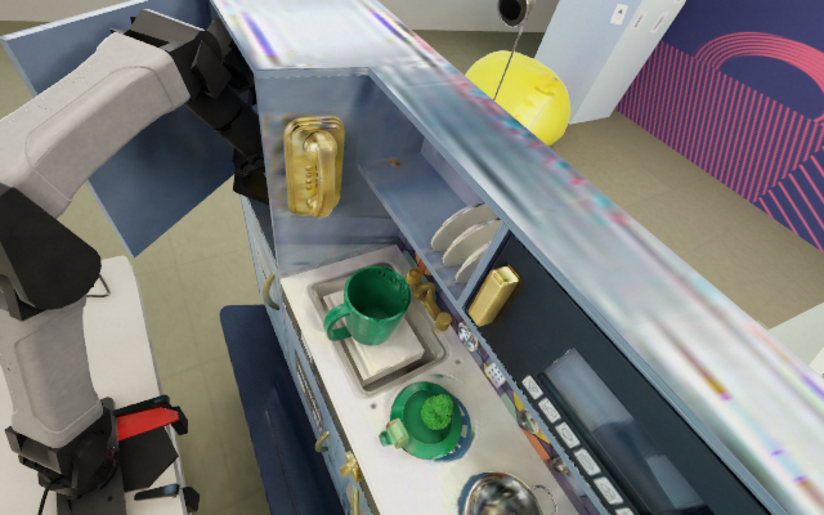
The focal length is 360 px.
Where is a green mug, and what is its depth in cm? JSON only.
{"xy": [381, 292], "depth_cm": 59.0}
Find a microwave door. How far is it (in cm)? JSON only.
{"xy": [596, 398], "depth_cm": 27.4}
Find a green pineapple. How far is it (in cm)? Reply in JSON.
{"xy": [438, 404], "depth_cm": 46.1}
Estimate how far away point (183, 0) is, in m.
0.464
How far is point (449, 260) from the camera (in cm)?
41.0
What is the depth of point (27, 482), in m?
0.500
